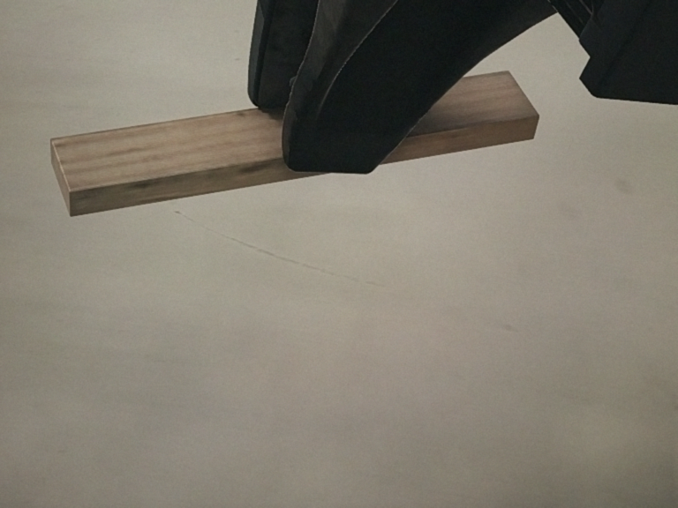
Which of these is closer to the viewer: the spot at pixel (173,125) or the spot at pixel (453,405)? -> spot at pixel (173,125)
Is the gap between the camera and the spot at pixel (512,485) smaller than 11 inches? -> No.
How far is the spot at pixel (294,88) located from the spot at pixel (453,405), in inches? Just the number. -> 4.9
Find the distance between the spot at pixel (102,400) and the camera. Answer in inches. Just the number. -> 15.2
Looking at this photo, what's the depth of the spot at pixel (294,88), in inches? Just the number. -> 11.4
